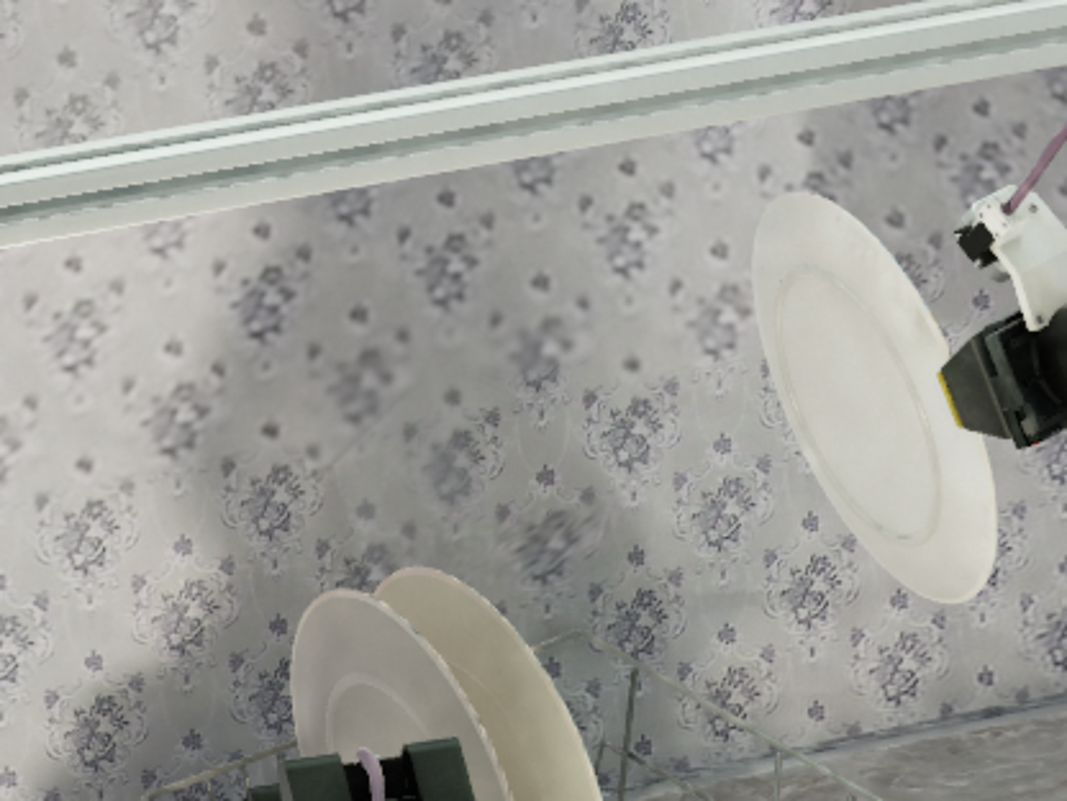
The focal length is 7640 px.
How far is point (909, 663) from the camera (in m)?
4.778
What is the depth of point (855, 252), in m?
4.263
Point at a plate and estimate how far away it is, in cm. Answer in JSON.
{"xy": [875, 468], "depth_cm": 434.2}
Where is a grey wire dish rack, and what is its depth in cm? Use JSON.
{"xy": [624, 750], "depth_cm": 460.6}
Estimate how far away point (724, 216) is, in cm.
461.2
